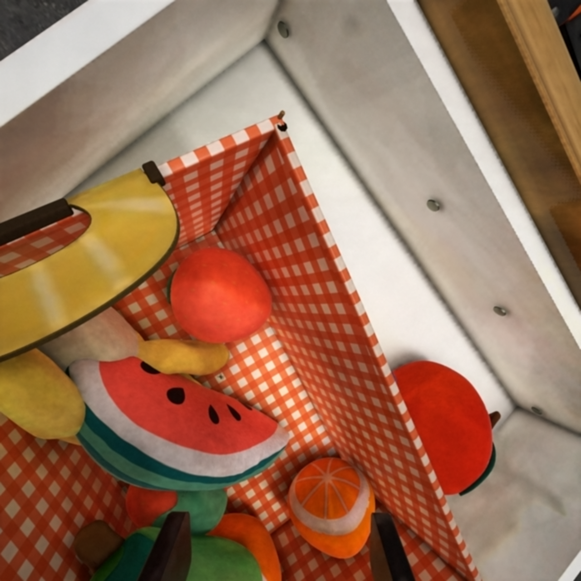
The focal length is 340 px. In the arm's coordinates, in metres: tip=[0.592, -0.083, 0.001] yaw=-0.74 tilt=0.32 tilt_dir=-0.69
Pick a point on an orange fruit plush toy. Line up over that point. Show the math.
Orange fruit plush toy: pixel (335, 527)
Going straight down, the gripper lands at: (245, 430)
Gap right in the picture ≈ 0.051 m
Gap up in the picture ≈ -0.063 m
Picture right, in the arm's axes = (cos(yaw), sin(yaw)) = (cos(-0.74), sin(-0.74)) = (0.738, -0.674)
Picture up, in the arm's axes = (-sin(yaw), cos(yaw)) = (0.674, 0.738)
Move = gap right × picture right + gap up × picture up = 0.051 × (0.738, -0.674) + (-0.063) × (0.674, 0.738) = (-0.005, -0.081) m
Target = tip + move = (0.592, -0.083) + (-0.005, -0.081) = (0.587, -0.164) m
Distance to move = √((-0.005)² + (-0.081)²) = 0.081 m
Lined up to begin with (within 0.02 m)? 0.081 ≥ 0.02, so no
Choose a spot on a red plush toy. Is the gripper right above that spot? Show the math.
Red plush toy: pixel (209, 293)
Going straight down, the gripper lands at: (245, 430)
Gap right in the picture ≈ -0.018 m
Gap up in the picture ≈ 0.079 m
Picture right, in the arm's axes = (cos(yaw), sin(yaw)) = (cos(-0.74), sin(-0.74)) = (0.738, -0.674)
Picture up, in the arm's axes = (-sin(yaw), cos(yaw)) = (0.674, 0.738)
Move = gap right × picture right + gap up × picture up = -0.018 × (0.738, -0.674) + 0.079 × (0.674, 0.738) = (0.040, 0.070) m
Target = tip + move = (0.592, -0.083) + (0.040, 0.070) = (0.632, -0.013) m
Distance to move = √(0.040² + 0.070²) = 0.081 m
Lined up (within 0.02 m)? 0.081 ≥ 0.02, so no
